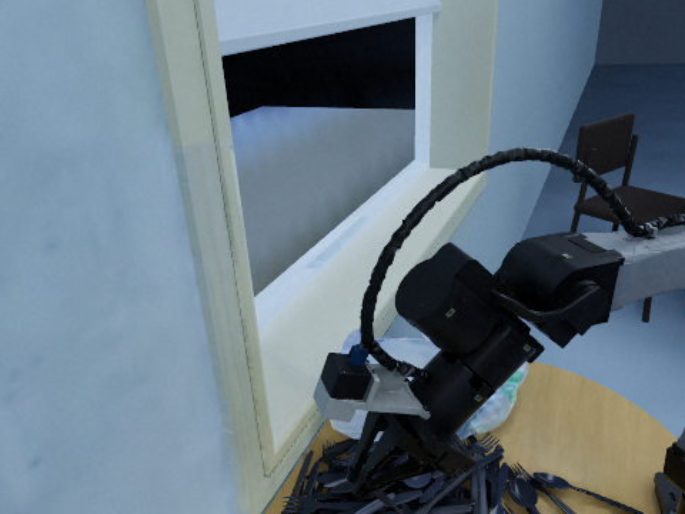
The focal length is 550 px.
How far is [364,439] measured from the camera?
498 mm

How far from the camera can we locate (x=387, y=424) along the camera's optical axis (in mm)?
496

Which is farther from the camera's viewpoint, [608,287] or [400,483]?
[400,483]

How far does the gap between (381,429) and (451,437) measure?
6.1 cm

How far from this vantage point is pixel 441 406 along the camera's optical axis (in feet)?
1.525

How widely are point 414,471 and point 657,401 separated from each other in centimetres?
196.7

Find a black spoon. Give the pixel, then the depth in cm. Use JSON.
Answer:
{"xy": [544, 476], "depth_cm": 86.0}

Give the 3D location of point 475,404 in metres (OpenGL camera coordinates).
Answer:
(0.112, -0.124, -0.469)

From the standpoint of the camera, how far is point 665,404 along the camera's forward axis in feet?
6.804

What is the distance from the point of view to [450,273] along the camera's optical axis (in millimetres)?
424

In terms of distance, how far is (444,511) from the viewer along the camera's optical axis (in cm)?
76.2

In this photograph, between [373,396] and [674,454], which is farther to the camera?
[674,454]

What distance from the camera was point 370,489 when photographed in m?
0.502

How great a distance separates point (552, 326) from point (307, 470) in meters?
0.546

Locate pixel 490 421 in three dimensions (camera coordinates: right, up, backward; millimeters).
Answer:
(252, -281, -953)

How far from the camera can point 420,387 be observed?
0.477 metres

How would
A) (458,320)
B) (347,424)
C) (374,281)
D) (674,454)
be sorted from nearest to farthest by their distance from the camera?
1. (374,281)
2. (458,320)
3. (674,454)
4. (347,424)

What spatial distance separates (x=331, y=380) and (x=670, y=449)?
50.7 centimetres
